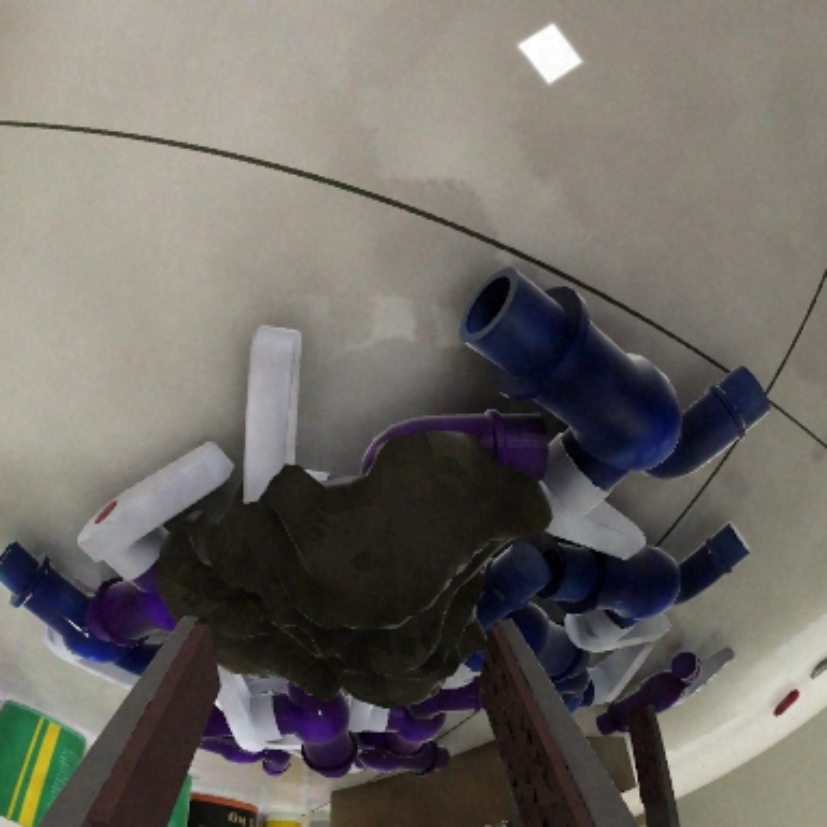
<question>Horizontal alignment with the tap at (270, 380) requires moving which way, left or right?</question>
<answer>left</answer>
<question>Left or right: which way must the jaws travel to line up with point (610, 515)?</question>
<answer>right</answer>
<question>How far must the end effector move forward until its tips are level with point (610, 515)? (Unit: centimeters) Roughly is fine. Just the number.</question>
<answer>3</answer>
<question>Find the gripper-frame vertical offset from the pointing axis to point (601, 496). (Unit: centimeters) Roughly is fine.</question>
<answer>up by 3</answer>
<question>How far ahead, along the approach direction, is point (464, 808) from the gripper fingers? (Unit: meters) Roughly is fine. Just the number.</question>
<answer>0.11</answer>
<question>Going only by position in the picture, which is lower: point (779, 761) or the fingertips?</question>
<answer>Point (779, 761).</answer>
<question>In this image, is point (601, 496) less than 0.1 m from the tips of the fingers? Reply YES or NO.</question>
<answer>YES.</answer>
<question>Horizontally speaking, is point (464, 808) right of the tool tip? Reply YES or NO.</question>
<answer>YES.</answer>
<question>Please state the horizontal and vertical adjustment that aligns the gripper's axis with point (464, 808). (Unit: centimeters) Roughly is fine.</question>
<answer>right by 8 and down by 25</answer>
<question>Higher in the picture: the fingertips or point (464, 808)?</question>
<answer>The fingertips.</answer>
